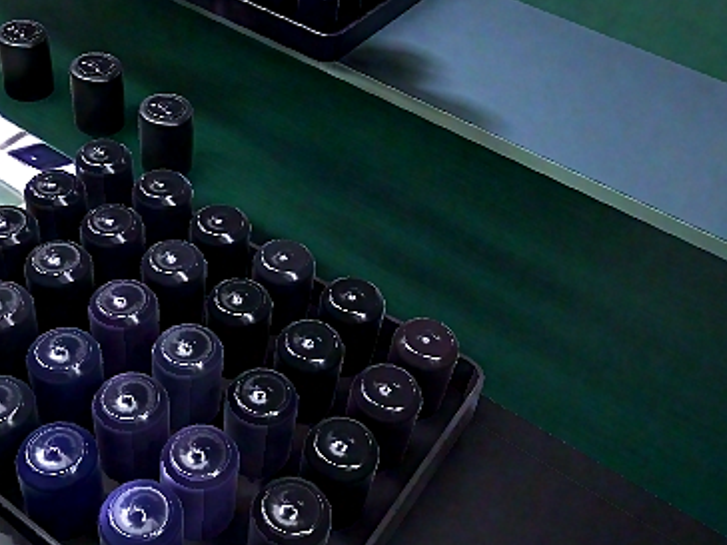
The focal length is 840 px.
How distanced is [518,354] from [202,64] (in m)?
0.622

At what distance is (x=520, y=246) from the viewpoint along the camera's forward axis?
100.5 cm

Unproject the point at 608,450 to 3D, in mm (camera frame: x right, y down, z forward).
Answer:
(232, 169, 818)

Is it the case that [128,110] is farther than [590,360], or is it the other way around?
[128,110]

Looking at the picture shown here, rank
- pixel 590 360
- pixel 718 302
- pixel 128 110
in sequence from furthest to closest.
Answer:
pixel 128 110
pixel 718 302
pixel 590 360

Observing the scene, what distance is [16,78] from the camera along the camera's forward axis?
40.73 inches

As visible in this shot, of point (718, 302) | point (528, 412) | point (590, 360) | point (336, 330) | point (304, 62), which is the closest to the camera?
point (336, 330)

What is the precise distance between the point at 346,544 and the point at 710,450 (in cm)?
38.5

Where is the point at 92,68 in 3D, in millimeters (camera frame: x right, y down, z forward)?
(-326, -245, 985)

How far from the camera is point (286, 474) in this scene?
715mm

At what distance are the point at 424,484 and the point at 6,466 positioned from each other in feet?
1.115

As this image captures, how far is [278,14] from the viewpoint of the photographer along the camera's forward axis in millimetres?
1183

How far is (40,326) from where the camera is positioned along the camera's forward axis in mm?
761

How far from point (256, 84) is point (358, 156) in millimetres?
201

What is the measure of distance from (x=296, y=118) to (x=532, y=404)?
1.665 feet

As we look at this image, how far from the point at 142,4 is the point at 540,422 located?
0.882m

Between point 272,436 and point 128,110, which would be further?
point 128,110

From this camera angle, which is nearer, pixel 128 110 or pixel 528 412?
pixel 528 412

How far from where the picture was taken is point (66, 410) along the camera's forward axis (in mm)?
675

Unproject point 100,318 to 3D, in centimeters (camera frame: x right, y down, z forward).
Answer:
(-22.2, 3.9, 69.8)

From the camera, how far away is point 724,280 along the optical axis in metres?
1.017

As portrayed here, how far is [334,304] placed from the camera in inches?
29.33

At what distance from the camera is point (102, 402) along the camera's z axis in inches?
25.05
